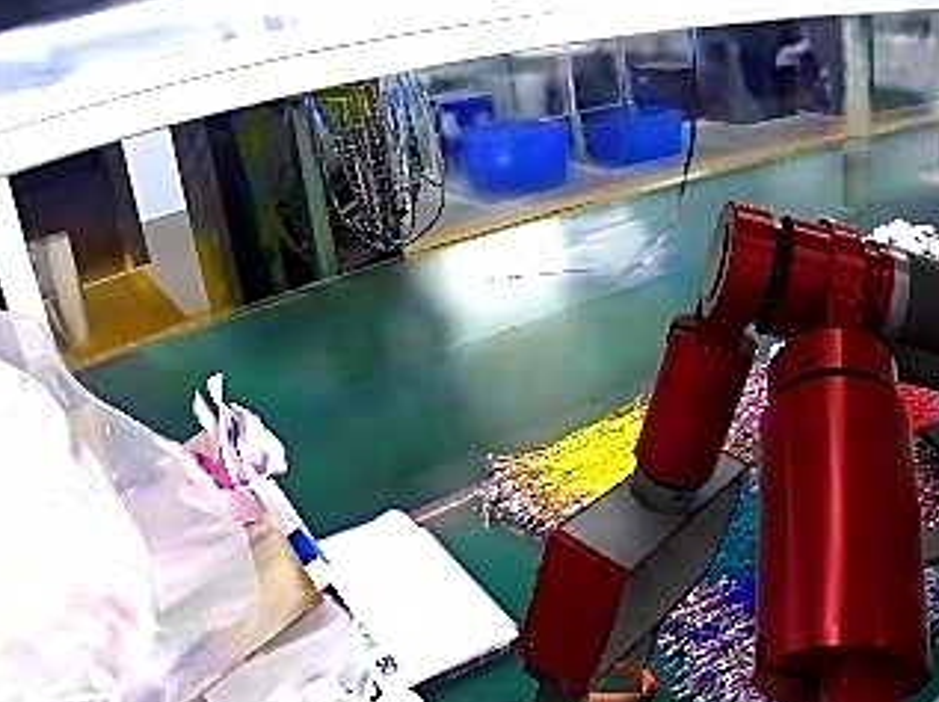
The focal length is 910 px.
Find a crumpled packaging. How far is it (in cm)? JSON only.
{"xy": [244, 505], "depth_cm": 55.2}
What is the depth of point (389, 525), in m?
0.840
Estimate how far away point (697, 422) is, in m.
0.417
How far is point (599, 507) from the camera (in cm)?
44.6
